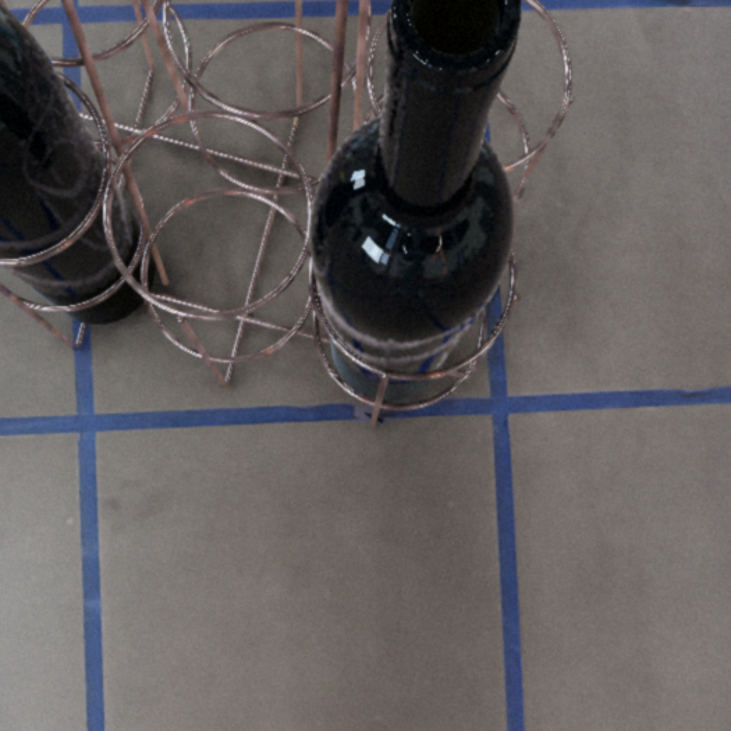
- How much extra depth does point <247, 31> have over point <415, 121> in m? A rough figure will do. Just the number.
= 0.22
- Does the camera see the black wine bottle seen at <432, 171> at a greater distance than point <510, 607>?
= No
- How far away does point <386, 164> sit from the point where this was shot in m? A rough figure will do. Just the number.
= 0.21
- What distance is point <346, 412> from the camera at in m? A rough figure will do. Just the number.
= 0.40
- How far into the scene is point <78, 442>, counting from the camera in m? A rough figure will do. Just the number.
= 0.38
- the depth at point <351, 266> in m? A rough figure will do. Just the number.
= 0.24
